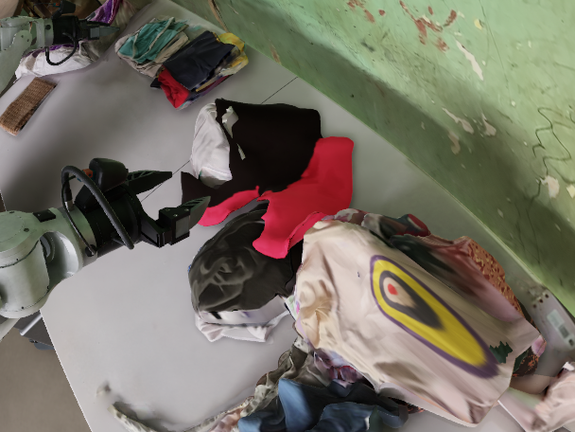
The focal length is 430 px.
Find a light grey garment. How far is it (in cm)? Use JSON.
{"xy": [253, 331], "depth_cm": 65.2}
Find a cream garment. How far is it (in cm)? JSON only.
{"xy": [339, 278], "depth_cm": 48.2}
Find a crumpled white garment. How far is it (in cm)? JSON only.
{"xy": [209, 148], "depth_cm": 73.1}
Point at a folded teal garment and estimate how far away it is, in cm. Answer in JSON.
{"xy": [147, 36], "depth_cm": 101.4}
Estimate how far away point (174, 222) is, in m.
0.493
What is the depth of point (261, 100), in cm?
82.9
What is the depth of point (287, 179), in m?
0.711
